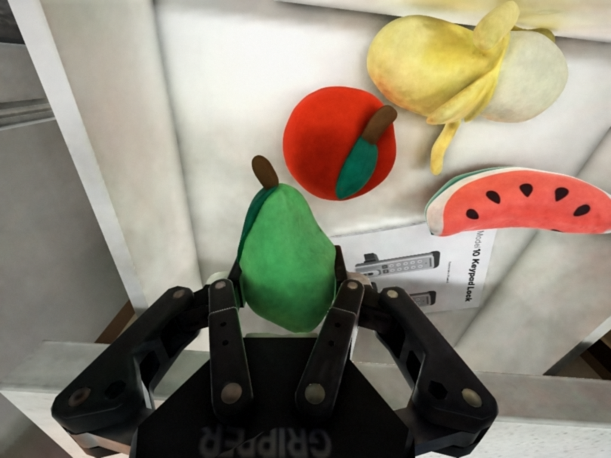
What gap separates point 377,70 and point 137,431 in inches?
7.97

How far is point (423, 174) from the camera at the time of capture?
231 mm

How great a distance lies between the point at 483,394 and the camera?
0.08 metres

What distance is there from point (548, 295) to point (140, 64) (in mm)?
398

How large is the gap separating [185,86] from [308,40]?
4.00 inches

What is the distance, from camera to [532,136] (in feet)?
0.70

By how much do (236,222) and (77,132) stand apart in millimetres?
148

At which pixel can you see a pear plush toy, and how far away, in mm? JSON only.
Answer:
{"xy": [294, 272], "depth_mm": 123}

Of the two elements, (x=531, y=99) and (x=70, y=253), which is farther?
(x=70, y=253)

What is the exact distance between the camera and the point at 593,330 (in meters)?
0.21

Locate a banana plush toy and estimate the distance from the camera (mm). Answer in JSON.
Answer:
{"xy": [487, 80], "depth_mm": 140}

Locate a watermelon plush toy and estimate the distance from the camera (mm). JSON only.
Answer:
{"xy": [488, 204], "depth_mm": 194}

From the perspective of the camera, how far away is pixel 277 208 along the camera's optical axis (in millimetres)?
123

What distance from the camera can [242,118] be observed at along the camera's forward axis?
208mm

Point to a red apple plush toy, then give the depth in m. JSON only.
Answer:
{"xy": [331, 139], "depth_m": 0.143}

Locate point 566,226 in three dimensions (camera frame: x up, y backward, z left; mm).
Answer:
(2, -191, -202)

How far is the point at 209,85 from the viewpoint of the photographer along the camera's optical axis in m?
0.20

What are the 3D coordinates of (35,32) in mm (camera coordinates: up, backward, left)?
(84, -105, 115)

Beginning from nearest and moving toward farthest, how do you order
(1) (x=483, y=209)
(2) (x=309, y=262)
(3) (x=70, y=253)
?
1. (2) (x=309, y=262)
2. (1) (x=483, y=209)
3. (3) (x=70, y=253)

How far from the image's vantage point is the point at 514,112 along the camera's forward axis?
6.34 inches

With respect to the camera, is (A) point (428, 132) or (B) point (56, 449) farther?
(B) point (56, 449)
